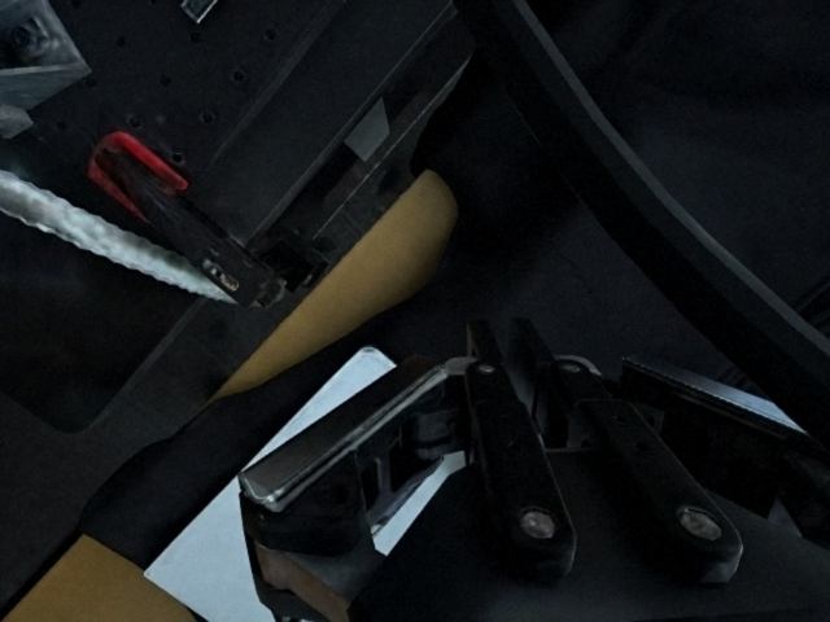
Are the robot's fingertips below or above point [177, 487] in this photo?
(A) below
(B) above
B
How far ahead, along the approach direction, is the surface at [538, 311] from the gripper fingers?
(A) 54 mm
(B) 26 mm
A
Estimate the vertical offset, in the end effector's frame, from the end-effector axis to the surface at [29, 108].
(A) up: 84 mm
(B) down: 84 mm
A
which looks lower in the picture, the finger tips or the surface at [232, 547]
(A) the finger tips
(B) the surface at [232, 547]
B
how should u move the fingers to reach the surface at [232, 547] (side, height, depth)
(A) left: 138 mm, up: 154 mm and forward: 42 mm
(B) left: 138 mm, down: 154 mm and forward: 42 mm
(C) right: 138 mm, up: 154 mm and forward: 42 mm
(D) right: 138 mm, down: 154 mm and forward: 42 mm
B
